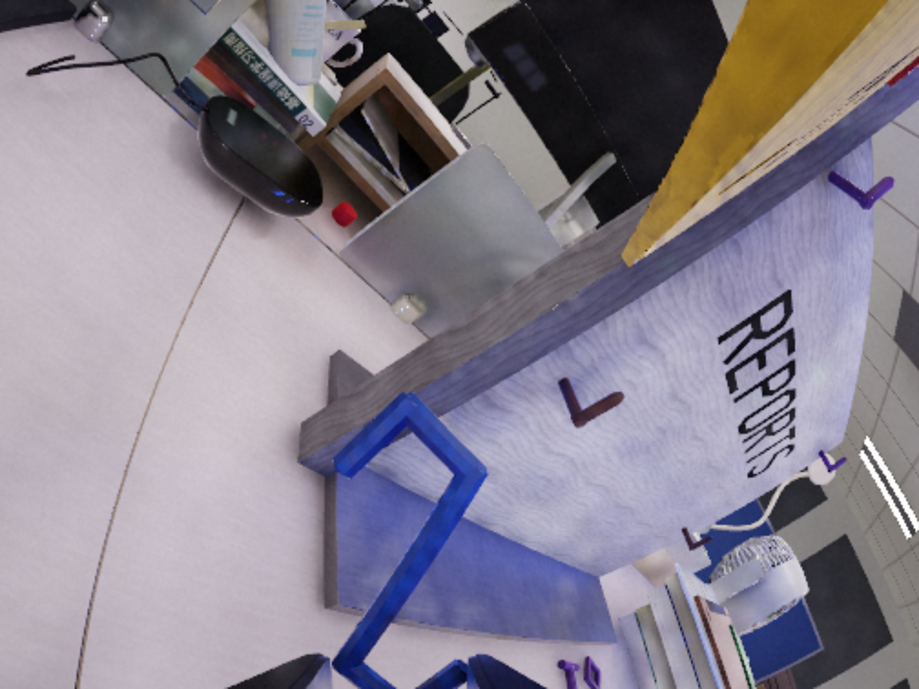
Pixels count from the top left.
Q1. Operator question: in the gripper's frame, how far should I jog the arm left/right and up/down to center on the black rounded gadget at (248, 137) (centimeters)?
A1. left by 12.3 cm, then up by 20.2 cm

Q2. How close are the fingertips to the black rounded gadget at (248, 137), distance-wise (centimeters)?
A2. 32.5 cm

